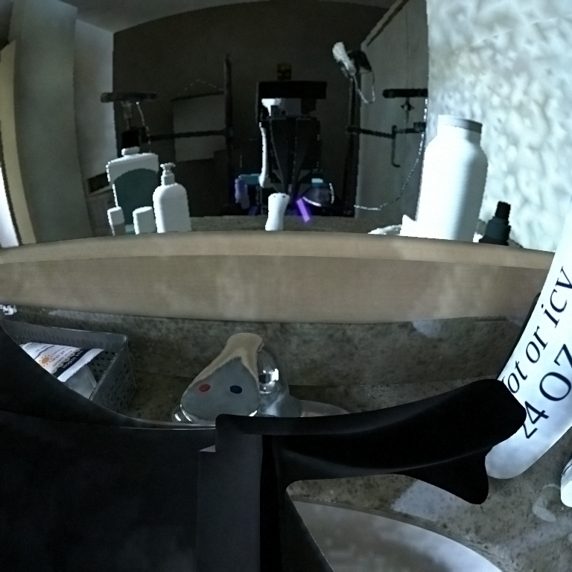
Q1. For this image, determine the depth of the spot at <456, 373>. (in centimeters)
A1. around 24.4 cm

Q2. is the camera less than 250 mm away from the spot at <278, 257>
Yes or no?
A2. yes

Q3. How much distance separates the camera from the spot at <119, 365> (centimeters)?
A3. around 21.1 cm

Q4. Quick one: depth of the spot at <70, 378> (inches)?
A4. around 7.8 in

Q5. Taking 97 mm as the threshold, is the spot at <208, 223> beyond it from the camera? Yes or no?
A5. yes

